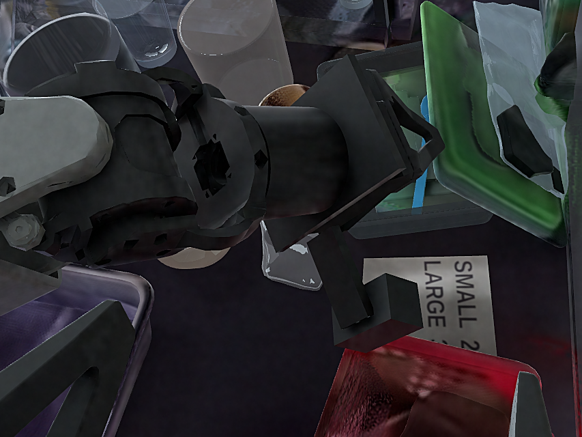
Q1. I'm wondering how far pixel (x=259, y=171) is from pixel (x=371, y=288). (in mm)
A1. About 85 mm.

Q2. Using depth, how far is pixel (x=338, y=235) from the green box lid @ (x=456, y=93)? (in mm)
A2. About 187 mm.

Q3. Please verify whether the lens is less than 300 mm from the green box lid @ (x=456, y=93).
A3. No.

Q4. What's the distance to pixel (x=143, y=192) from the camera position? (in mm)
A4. About 248 mm.

